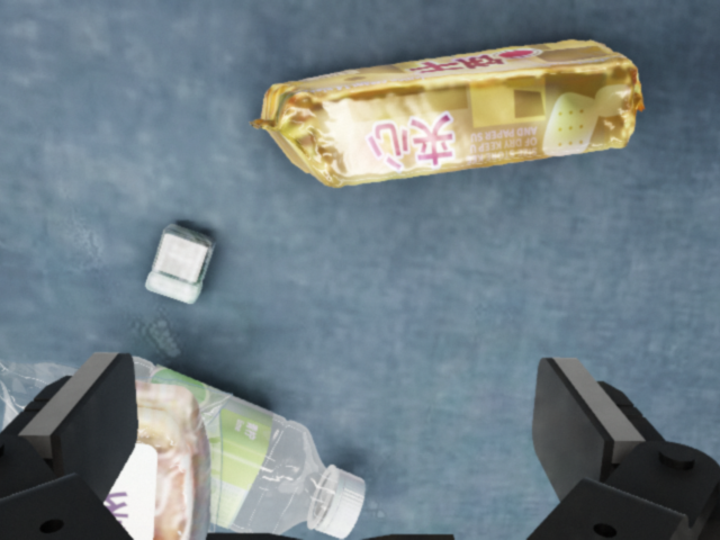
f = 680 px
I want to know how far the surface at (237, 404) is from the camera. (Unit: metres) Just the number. 0.384
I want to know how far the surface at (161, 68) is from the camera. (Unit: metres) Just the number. 0.351
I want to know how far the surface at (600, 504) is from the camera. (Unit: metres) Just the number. 0.081
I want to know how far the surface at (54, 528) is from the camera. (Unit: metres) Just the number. 0.076
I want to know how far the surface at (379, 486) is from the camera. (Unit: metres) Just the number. 0.422
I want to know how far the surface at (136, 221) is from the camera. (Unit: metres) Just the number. 0.371
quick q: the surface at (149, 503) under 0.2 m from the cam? No.
